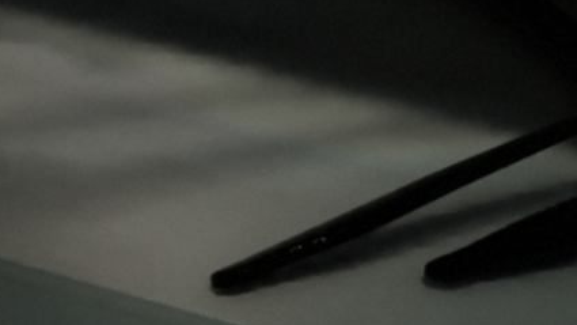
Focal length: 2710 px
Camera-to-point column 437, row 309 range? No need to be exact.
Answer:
Approximately 44 cm.
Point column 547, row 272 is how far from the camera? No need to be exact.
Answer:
That's 45 cm.
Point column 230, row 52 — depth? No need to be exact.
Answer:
Somewhere near 53 cm.
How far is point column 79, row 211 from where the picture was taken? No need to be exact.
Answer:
About 46 cm.
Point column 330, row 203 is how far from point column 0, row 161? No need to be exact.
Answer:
approx 6 cm
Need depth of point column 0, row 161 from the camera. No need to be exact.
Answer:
It's about 47 cm away.
